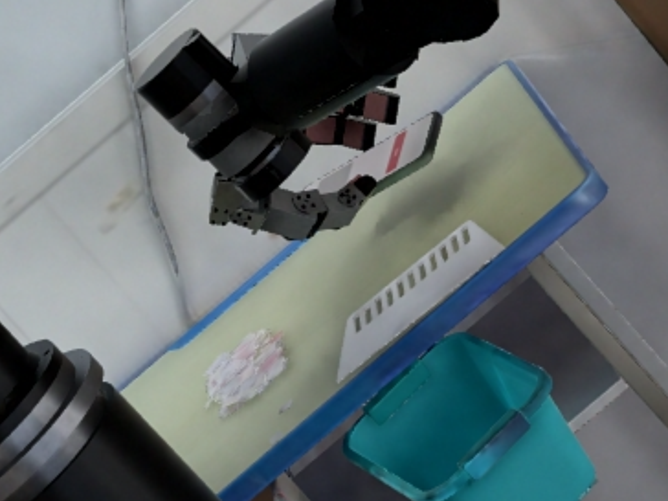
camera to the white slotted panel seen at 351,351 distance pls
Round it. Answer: About 2.7 m
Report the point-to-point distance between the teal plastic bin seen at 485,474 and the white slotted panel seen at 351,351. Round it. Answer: About 0.2 m
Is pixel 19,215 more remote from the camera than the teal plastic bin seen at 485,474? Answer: Yep
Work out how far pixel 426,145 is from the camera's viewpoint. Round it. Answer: About 2.8 m
